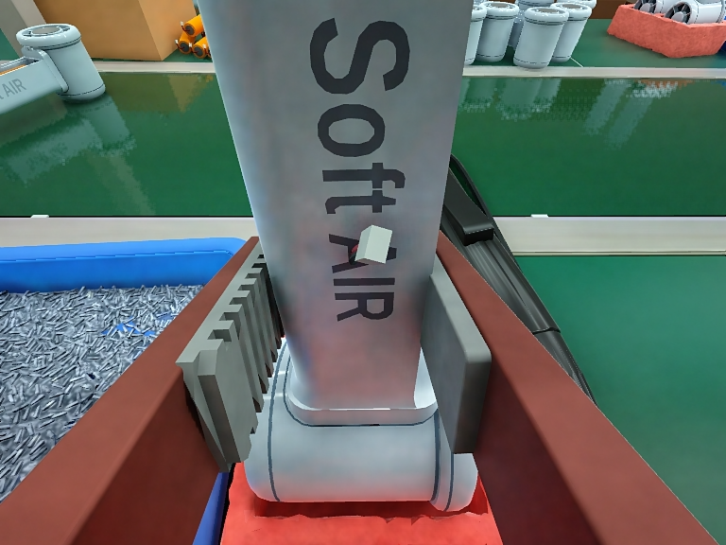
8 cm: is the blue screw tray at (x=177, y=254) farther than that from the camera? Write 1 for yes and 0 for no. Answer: 1
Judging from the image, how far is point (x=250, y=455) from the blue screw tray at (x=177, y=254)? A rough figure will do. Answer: 14 cm
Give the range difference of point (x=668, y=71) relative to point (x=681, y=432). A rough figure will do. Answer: 33 cm
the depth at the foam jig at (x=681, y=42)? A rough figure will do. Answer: 52 cm
